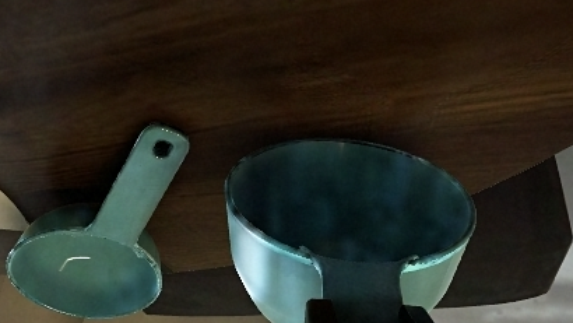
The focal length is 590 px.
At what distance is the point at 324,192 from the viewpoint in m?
0.27

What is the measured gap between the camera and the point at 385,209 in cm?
26.4

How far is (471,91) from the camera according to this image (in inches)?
9.14

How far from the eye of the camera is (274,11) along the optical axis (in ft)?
0.67

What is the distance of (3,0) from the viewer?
204 mm

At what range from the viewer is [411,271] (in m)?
0.18

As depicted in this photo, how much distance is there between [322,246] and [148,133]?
9.3 centimetres

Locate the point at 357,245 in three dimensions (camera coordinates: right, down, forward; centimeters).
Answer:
(3.2, 3.8, 26.9)

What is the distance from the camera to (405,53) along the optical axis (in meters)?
0.22

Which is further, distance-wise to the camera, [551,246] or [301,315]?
[551,246]

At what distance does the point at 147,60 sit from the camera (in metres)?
0.23

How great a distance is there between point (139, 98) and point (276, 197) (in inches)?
2.86

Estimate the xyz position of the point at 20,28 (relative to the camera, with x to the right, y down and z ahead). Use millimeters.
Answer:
(-98, -49, 215)

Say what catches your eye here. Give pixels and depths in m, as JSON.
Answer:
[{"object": "medium teal measuring cup", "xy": [104, 253], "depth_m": 0.353}]

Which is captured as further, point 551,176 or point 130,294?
point 551,176

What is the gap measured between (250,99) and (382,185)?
7.0cm

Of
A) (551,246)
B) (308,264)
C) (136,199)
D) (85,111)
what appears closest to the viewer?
(308,264)

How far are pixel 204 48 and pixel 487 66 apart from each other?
104 millimetres
